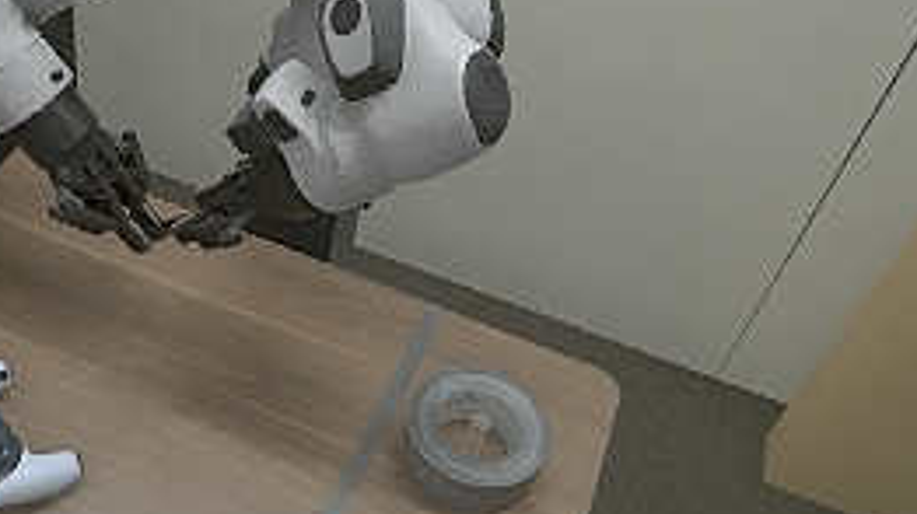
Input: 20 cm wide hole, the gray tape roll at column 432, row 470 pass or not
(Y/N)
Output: Y.
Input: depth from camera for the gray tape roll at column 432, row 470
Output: ~96.6 cm.
